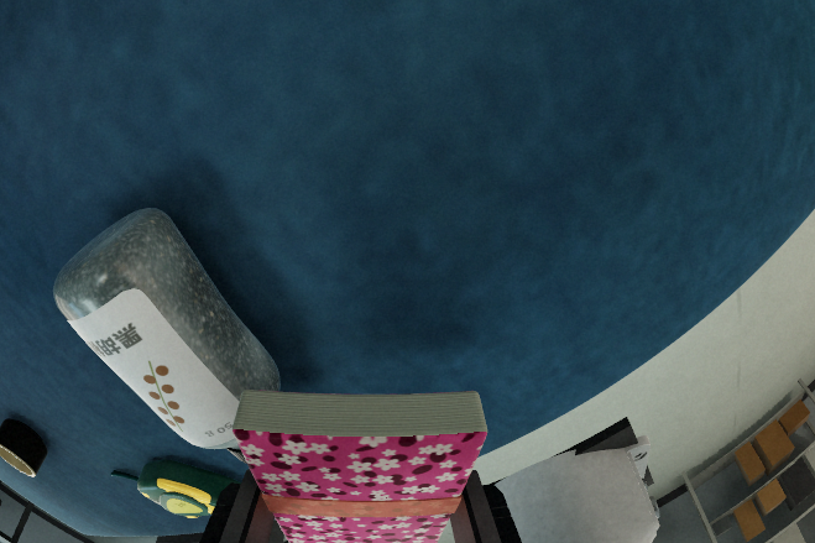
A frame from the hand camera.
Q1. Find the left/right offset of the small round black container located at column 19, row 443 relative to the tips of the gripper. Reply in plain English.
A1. Roughly 0.332 meters left for the small round black container located at column 19, row 443.

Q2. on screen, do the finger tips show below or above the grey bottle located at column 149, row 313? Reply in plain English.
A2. In the image, the finger tips are below the grey bottle located at column 149, row 313.

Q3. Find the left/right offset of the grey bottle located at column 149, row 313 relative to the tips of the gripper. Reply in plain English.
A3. Roughly 0.071 meters left for the grey bottle located at column 149, row 313.

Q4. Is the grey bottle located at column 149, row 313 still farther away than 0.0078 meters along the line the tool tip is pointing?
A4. yes

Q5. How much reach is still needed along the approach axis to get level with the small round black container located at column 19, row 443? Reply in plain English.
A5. The small round black container located at column 19, row 443: 0.113 meters.

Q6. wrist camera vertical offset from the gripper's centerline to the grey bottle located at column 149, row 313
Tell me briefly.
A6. It's 0.055 meters up.

